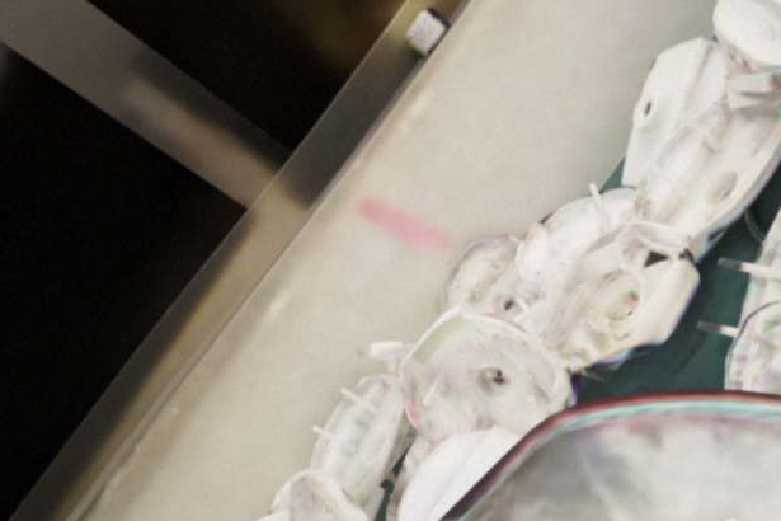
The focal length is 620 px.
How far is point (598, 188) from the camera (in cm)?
59.0
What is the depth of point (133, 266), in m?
0.609
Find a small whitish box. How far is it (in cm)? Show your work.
Location: (422, 47)
Endpoints: (412, 50), (439, 14)
Span in the image = √((439 − 412)² + (50 − 14)²) = 45 px
Real span ≈ 4.1 cm
Depth = focal length × real span ÷ span in the image = 620 × 4.1 ÷ 45 = 56.5 cm
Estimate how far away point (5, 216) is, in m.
0.568
